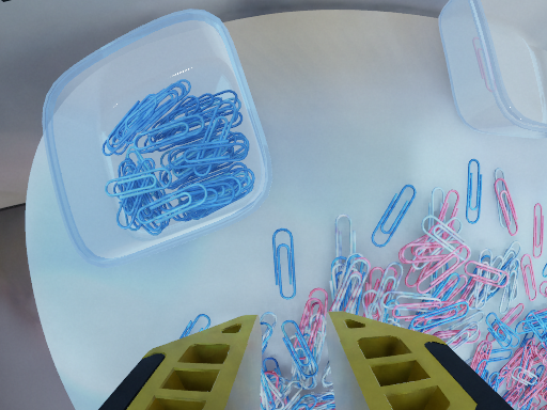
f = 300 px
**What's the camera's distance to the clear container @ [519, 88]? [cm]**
11.8 centimeters.

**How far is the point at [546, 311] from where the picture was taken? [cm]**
11.7 centimeters.

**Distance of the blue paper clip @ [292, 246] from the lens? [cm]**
12.5 centimeters.

